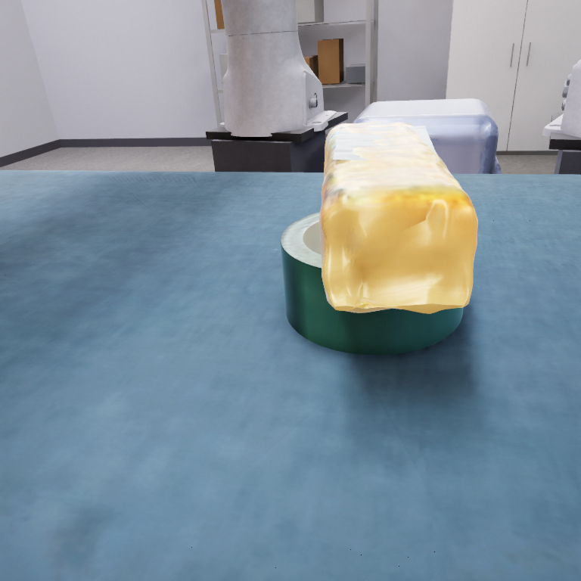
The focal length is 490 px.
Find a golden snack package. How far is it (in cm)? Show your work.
Pixel: (378, 203)
Edge pixels: (319, 216), (477, 218)
Apparent size = √((477 − 319)² + (218 − 216)²) = 158 px
True size ≈ 5.4 cm
Depth = focal length × true size ÷ apparent size = 490 × 5.4 ÷ 158 = 16.7 cm
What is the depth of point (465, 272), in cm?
17.0
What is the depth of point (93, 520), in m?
0.168
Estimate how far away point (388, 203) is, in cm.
17.0
